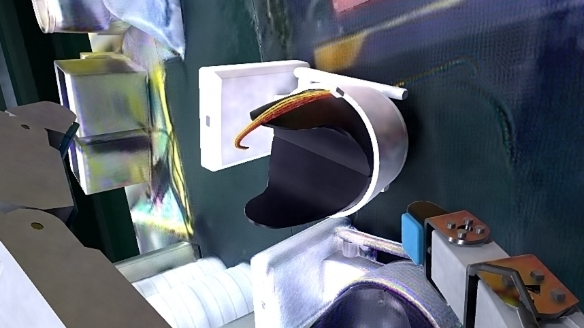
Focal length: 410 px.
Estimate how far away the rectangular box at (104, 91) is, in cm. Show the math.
Actual span ≈ 18.0 cm
Edges: (60, 98), (146, 85)
Span in pixels = sqrt((146 - 60)^2 + (98 - 85)^2) = 87 px
Depth = focal length * actual span / span in pixels = 410 * 18.0 / 87 = 84.8 cm
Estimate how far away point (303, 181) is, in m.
0.339
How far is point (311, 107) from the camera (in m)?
0.284
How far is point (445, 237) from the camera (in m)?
0.168
